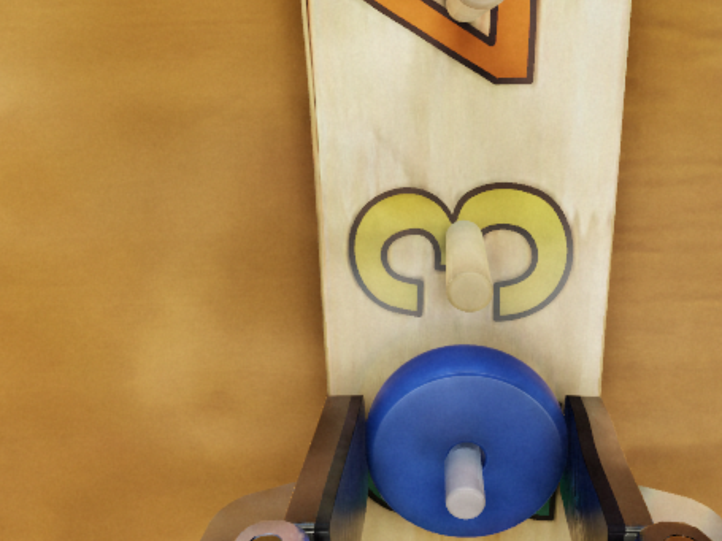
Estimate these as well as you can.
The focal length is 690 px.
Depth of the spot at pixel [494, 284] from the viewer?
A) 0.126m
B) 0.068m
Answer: A
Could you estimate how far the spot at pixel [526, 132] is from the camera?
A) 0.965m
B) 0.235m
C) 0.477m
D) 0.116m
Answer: D
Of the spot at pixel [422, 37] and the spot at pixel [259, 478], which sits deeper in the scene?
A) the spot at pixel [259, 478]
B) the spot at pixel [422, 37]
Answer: A
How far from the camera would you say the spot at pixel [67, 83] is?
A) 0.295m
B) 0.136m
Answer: B
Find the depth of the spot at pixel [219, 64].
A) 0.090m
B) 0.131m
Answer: B
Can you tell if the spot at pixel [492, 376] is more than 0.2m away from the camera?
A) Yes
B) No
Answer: B
